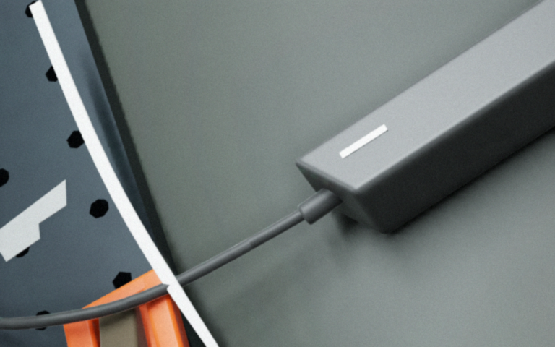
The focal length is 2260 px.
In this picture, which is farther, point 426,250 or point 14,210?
point 14,210

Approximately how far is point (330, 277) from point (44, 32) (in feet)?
0.351

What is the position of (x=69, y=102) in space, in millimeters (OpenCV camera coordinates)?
(-58, -20, 626)

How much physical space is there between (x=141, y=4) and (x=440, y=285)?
142 millimetres

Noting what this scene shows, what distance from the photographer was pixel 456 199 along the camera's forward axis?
612 millimetres

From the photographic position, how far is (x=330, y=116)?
2.098 ft

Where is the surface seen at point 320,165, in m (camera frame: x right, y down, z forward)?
(0.011, -0.002, 0.600)

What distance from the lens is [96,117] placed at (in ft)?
2.141

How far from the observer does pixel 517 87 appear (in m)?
0.590

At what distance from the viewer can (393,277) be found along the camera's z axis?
608mm

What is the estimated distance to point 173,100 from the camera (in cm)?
66.2

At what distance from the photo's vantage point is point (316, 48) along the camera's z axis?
2.139 feet

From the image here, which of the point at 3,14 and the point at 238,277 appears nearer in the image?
the point at 238,277

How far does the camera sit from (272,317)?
616 millimetres

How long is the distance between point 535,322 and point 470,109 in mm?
58

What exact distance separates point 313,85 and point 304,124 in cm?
1.3

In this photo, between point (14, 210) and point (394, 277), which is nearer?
point (394, 277)
